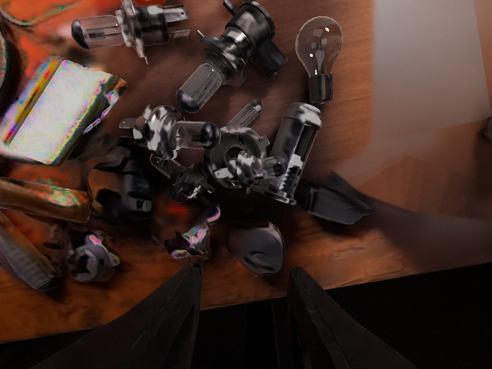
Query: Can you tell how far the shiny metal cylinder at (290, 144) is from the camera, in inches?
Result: 6.3 inches
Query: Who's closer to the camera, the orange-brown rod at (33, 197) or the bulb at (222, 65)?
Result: the bulb
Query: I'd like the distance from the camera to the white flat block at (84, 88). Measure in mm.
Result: 179 millimetres
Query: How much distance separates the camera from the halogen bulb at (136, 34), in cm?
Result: 15.6 centimetres
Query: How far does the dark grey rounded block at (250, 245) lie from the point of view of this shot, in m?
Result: 0.178 metres
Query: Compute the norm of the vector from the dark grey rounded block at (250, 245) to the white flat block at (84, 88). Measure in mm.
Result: 157 millimetres
